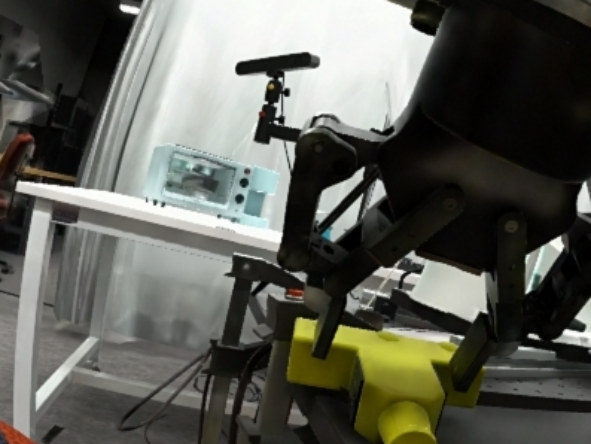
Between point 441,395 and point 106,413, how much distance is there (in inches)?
68.86

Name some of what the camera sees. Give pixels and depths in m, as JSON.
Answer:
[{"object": "toaster oven", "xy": [259, 182], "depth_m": 1.675}]

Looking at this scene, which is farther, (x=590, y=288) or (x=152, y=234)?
(x=152, y=234)

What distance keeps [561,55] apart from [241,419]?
0.27 m

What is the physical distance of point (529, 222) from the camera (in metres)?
0.17

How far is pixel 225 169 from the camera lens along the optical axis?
1694 millimetres

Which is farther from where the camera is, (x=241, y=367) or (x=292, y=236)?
(x=241, y=367)

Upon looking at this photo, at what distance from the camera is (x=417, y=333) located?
1.395ft

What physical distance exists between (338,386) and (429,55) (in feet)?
0.56

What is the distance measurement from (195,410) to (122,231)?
42.57 inches

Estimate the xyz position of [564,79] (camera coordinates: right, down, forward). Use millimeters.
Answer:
(75, -44, 120)

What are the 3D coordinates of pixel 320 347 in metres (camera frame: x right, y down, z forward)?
(0.011, 0.056, 0.211)

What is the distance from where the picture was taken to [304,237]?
0.18m

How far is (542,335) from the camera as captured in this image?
0.19 meters

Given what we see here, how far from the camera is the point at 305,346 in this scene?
242 mm

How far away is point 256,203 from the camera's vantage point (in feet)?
5.85

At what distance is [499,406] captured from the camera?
0.29 metres

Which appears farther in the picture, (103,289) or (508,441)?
(103,289)
